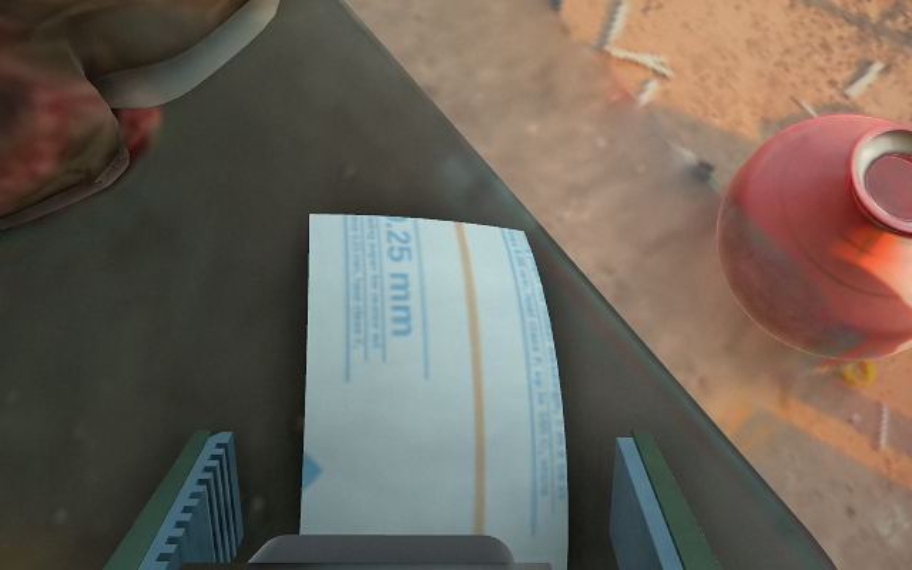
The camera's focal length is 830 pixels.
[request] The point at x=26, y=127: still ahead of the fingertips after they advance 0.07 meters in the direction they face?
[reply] nope
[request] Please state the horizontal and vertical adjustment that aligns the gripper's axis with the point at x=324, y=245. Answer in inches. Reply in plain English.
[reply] The sideways and vertical offset from the gripper's axis to the point at x=324, y=245 is 0.9 inches left and 1.6 inches up.
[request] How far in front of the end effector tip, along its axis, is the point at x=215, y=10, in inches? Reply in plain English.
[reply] The approach-axis offset between the TCP and the point at x=215, y=10 is 3.2 inches.
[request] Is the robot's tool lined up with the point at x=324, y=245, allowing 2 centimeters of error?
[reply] nope
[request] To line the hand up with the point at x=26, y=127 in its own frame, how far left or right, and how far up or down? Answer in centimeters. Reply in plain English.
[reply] The in-plane displacement from the gripper axis to the point at x=26, y=127 amounts to 8.9 centimeters left and 6.4 centimeters up.
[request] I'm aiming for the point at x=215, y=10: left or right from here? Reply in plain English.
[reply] Aligning the TCP with the point at x=215, y=10 requires a shift to the left.
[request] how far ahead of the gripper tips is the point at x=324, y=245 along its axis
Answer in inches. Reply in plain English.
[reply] Along the tool axis, the point at x=324, y=245 sits beyond the tool tip by 1.2 inches.
